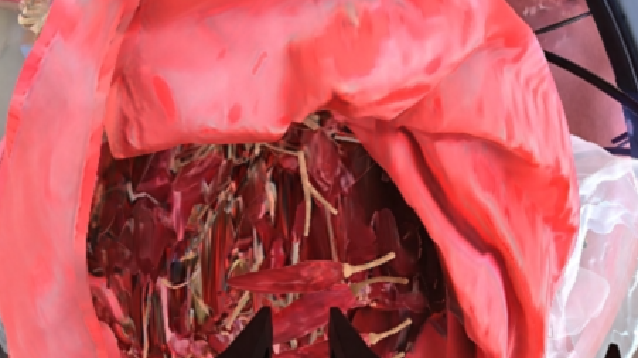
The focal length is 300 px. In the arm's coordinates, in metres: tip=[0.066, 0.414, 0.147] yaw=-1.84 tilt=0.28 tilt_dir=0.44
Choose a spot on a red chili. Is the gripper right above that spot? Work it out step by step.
Red chili: at (266, 282)
Going straight down, the gripper lands at: (333, 226)
Gap right in the picture: about -0.041 m
Gap up in the picture: about -0.030 m
Picture right, in the arm's axes = (cos(yaw), sin(yaw)) = (cos(-1.84), sin(-1.84)) = (-0.266, -0.964)
Picture up, in the arm's axes = (-sin(yaw), cos(yaw)) = (0.964, -0.266)
Move = gap right * picture right + gap up * picture up = -0.041 * (-0.266, -0.964) + (-0.030) * (0.964, -0.266) = (-0.018, 0.048) m
New position = tip + move = (0.066, 0.414) + (-0.018, 0.048) = (0.048, 0.462) m
Distance to move = sqrt((-0.018)^2 + 0.048^2) = 0.051 m
Lined up (within 0.02 m)? 0.051 >= 0.02, so no
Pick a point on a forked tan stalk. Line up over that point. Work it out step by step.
Forked tan stalk: at (316, 194)
Going straight down, the gripper lands at: (333, 226)
Gap right in the picture: about -0.010 m
Gap up in the picture: about 0.028 m
Picture right, in the arm's axes = (cos(yaw), sin(yaw)) = (cos(-1.84), sin(-1.84)) = (-0.266, -0.964)
Picture up, in the arm's axes = (-sin(yaw), cos(yaw)) = (0.964, -0.266)
Move = gap right * picture right + gap up * picture up = -0.010 * (-0.266, -0.964) + 0.028 * (0.964, -0.266) = (0.030, 0.002) m
New position = tip + move = (0.066, 0.414) + (0.030, 0.002) = (0.096, 0.416) m
Distance to move = sqrt(0.030^2 + 0.002^2) = 0.030 m
Lined up already (within 0.02 m)? 0.030 >= 0.02, so no
